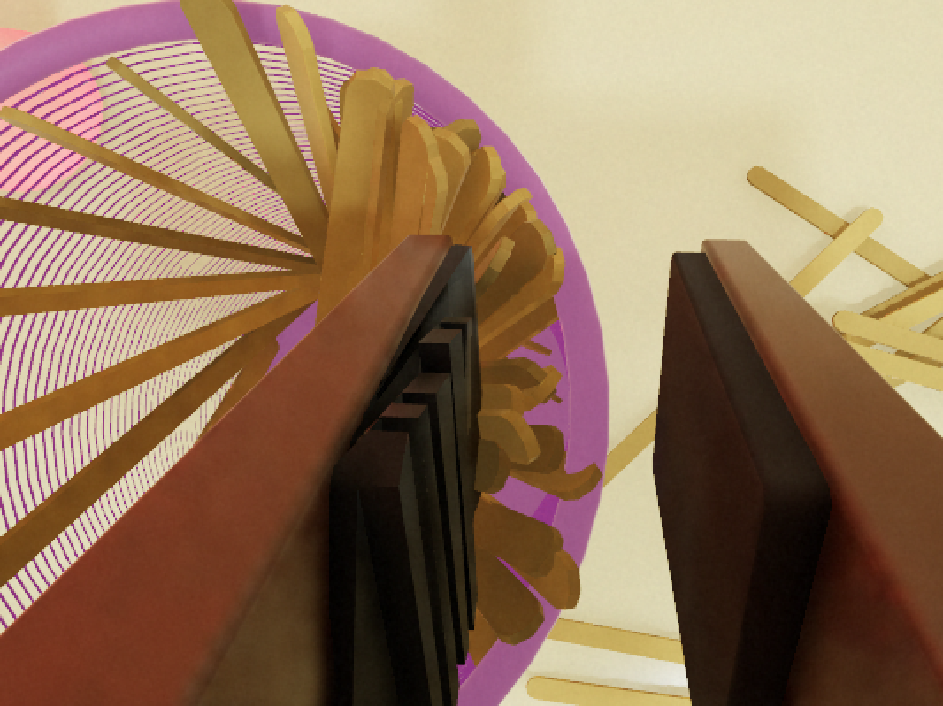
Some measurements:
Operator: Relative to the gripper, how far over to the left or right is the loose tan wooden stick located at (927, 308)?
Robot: Right 8.3 centimetres.
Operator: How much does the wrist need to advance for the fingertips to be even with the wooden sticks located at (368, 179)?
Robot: 2.0 centimetres.
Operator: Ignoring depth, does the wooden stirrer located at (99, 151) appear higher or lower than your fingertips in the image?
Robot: Higher.
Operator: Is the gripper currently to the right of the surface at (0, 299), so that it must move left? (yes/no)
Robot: Yes.
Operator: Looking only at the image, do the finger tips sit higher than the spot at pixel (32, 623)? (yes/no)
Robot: Yes.
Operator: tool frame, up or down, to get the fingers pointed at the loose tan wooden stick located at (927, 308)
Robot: Down.
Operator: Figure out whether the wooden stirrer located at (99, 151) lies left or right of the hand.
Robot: Left.
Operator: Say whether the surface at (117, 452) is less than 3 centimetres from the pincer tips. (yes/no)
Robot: No.
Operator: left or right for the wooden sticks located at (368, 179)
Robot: Left.
